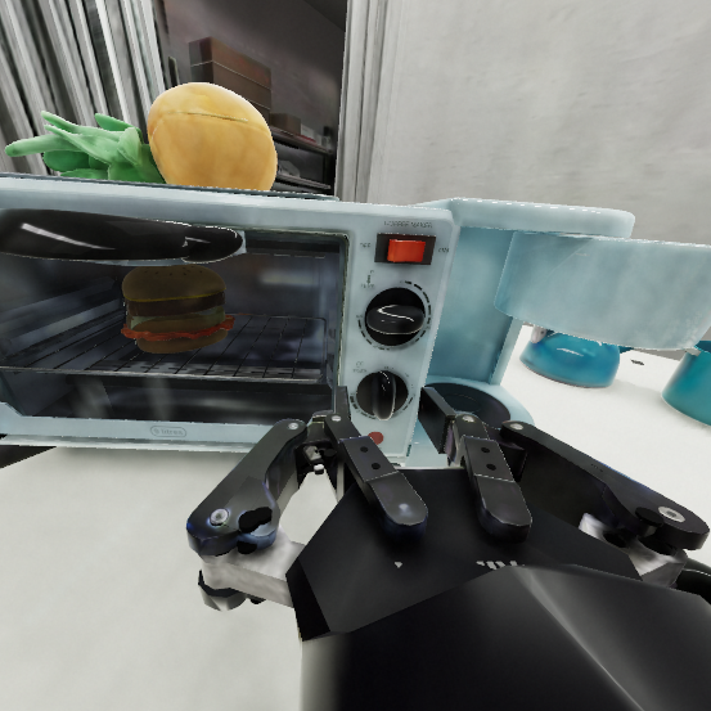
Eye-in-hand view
What's the z-distance of the point at [10, 541] from the camera in millimetres? Just the number. -> 159
Can you tell how far the point at [428, 149] is from the camera in millimetres? Just the number. -> 998
Taking the point at [670, 513] as the closer one, how much farther is the point at [94, 634] in millimetres? Just the number. -> 47
Is the point at [441, 400] farther from the camera than the point at [471, 115], or is it the other way around? -> point at [471, 115]
camera to the point at [367, 278] distance pls
Measure in millimetres. Just the number. -> 163
Could you work out the distance between the point at [94, 634] and the point at [367, 278] in millimetres? Just the number. -> 233
